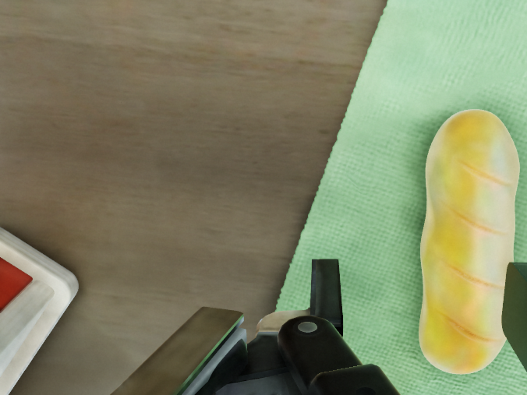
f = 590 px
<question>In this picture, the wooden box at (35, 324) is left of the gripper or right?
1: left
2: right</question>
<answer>1</answer>
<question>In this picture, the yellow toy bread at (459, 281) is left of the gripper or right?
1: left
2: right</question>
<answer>2</answer>
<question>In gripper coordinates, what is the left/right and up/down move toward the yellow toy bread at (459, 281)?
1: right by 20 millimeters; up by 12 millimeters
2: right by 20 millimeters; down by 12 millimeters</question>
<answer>2</answer>
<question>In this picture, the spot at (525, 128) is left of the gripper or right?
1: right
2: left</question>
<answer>1</answer>
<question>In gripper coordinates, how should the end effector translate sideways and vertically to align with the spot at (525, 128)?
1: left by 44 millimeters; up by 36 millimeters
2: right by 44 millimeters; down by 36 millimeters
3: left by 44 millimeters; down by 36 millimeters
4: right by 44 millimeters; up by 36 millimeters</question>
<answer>4</answer>
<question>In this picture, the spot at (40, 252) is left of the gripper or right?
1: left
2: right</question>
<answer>1</answer>
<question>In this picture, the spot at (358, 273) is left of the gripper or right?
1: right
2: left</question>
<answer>2</answer>
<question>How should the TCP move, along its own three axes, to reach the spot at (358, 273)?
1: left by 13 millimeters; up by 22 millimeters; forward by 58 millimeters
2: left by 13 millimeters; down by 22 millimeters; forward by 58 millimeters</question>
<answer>2</answer>
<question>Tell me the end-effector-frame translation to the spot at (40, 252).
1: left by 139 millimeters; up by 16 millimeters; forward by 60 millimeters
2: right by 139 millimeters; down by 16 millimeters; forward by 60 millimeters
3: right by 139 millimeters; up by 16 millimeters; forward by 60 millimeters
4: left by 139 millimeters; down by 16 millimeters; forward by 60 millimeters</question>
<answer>4</answer>
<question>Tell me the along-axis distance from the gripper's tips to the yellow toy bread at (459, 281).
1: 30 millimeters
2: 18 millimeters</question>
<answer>1</answer>
